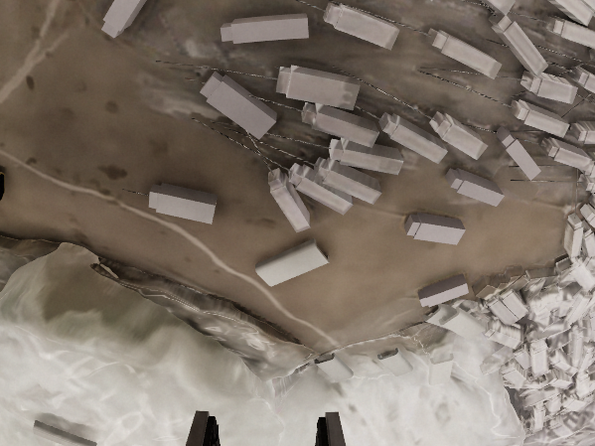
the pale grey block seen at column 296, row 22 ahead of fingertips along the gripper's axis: 4 cm
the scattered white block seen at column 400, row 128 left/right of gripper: right
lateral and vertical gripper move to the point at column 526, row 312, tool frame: 14 cm right, then 1 cm down
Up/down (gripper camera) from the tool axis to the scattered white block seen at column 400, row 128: up
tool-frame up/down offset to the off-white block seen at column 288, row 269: 2 cm up
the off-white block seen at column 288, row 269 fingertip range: 8 cm
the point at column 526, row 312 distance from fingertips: 16 cm
